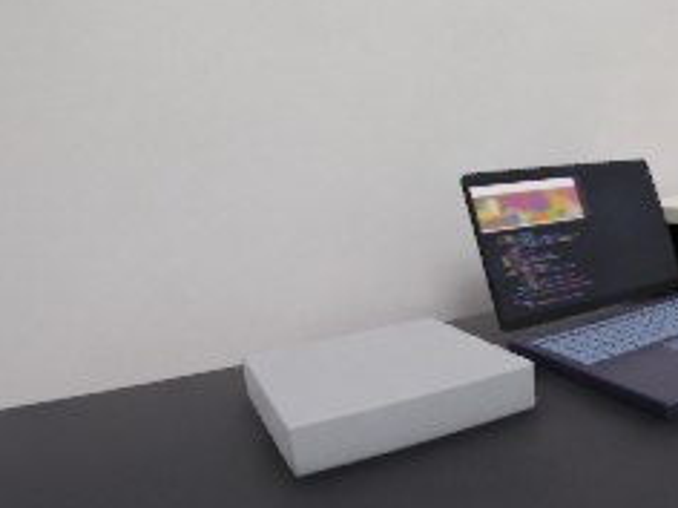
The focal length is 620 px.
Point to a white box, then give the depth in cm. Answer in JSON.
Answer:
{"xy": [351, 408], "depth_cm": 45.8}

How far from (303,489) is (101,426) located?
26.8 cm

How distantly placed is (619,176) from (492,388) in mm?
428

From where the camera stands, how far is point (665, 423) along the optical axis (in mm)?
434

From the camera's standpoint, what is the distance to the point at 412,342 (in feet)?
1.98

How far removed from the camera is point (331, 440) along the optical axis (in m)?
0.45

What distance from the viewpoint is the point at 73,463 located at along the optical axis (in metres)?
0.51

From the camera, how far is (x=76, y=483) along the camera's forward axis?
46.6 cm

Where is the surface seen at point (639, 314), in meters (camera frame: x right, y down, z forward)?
(0.356, 0.073, 0.670)

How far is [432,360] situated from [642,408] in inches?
7.50

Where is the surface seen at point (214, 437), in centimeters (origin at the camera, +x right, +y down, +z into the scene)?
(-11.8, 16.5, 54.0)

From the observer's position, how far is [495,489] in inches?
15.43

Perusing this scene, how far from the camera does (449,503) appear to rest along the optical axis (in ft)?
1.26

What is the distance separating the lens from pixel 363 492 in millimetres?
417

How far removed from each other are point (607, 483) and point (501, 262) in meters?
0.34
